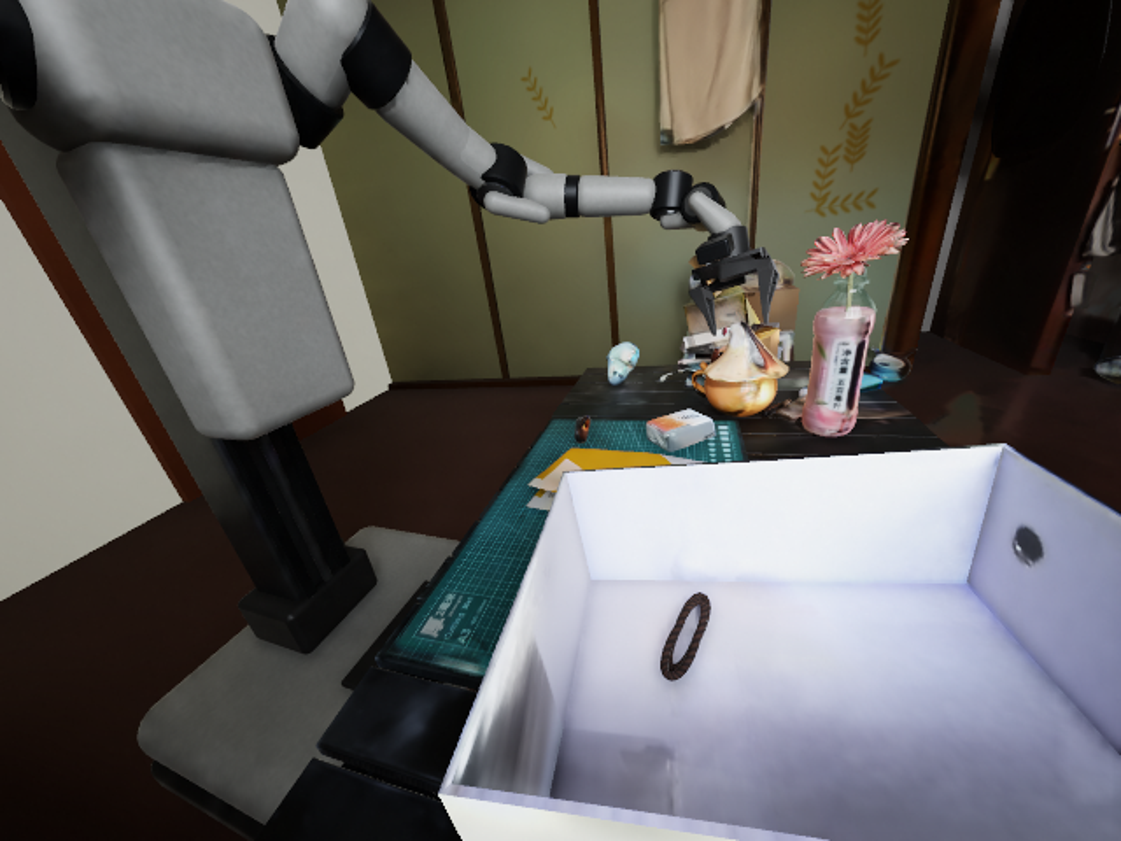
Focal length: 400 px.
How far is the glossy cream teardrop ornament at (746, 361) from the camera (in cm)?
56.9
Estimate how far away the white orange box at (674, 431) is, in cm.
53.5
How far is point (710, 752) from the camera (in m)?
0.214
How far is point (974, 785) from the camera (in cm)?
18.4
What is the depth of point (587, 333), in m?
2.212
